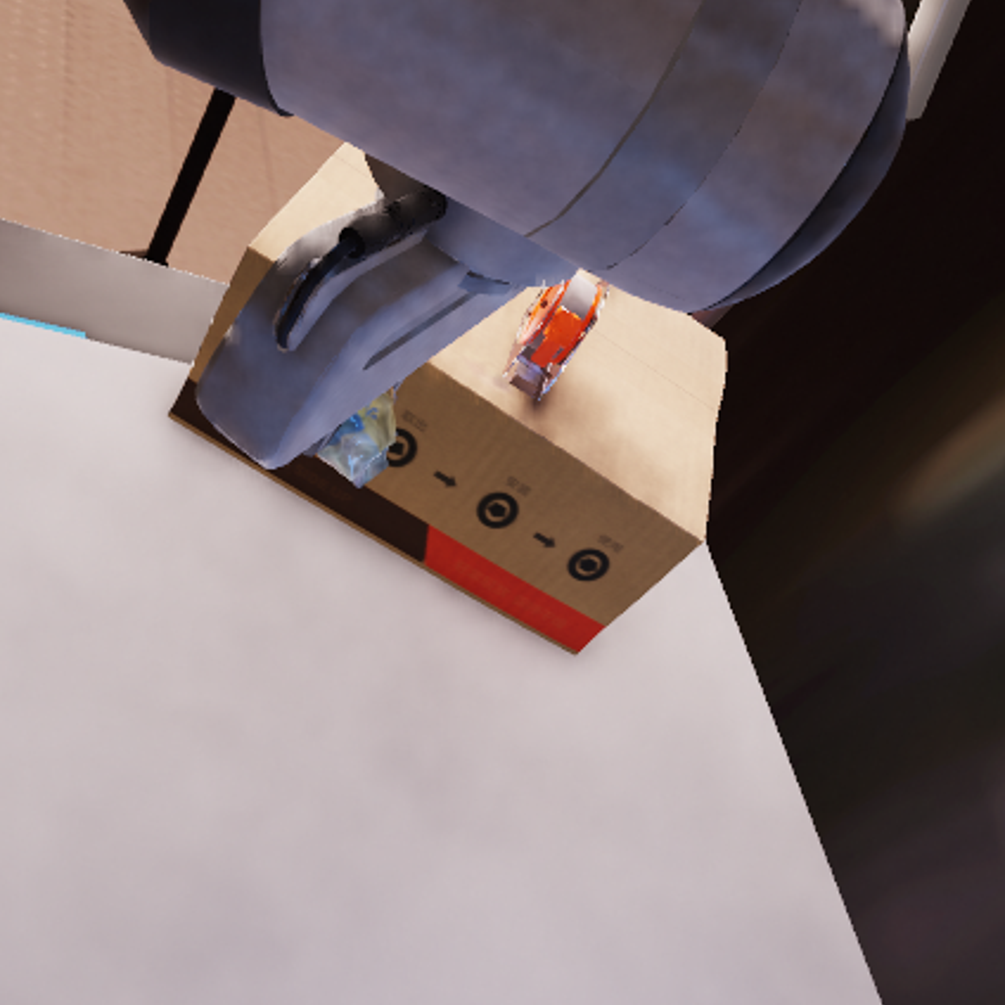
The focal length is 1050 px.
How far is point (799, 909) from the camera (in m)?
0.619
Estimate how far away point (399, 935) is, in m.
0.474
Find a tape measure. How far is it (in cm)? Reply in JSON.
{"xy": [553, 333], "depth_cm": 54.8}
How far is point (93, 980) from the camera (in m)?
0.398
